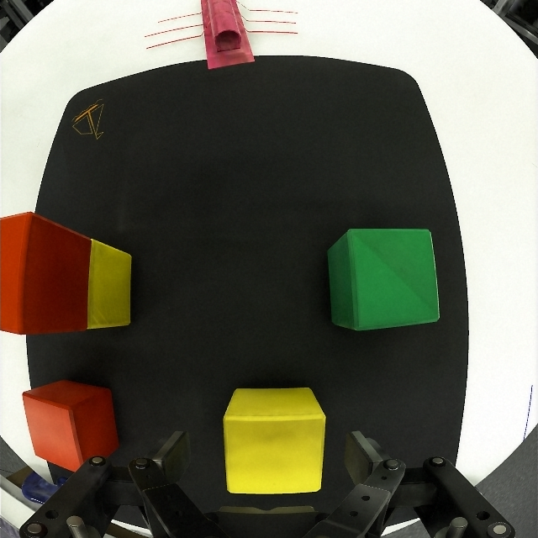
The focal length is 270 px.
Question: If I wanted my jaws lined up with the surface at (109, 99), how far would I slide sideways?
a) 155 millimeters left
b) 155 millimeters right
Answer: a) 155 millimeters left

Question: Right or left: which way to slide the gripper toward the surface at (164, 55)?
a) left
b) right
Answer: a) left

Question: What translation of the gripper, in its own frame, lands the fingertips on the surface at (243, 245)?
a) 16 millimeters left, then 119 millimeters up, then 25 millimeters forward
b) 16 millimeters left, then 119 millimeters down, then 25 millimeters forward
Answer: a) 16 millimeters left, then 119 millimeters up, then 25 millimeters forward

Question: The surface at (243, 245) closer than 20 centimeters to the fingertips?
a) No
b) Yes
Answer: b) Yes

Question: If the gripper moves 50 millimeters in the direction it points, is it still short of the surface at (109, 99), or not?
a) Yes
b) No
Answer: b) No

